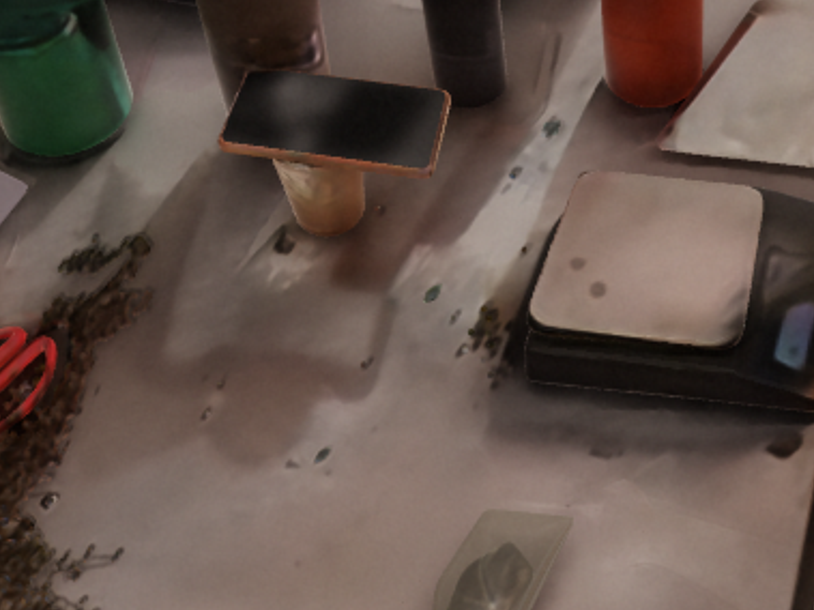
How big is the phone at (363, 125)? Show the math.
Actual size ≈ 16.2 cm
Edge pixels: (230, 109), (442, 135)
Apparent size = sqrt((442 - 230)^2 + (135 - 109)^2) = 214 px
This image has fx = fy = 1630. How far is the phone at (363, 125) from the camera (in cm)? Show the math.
Distance = focal length * actual size / apparent size = 1630 * 16.2 / 214 = 123.4 cm
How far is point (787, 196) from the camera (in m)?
1.224
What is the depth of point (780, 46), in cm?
135.0
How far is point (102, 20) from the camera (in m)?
1.268
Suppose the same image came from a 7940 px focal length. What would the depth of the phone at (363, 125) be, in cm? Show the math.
Distance = focal length * actual size / apparent size = 7940 * 16.2 / 214 = 601.1 cm
